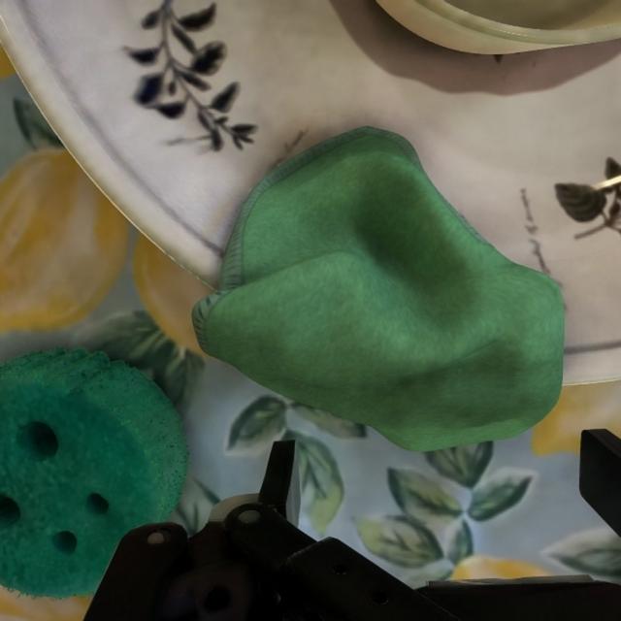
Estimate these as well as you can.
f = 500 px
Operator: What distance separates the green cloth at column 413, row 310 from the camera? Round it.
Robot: 0.15m.
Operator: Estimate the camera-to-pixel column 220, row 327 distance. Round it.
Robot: 0.14m.
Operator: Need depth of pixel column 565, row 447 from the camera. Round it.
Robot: 0.23m.
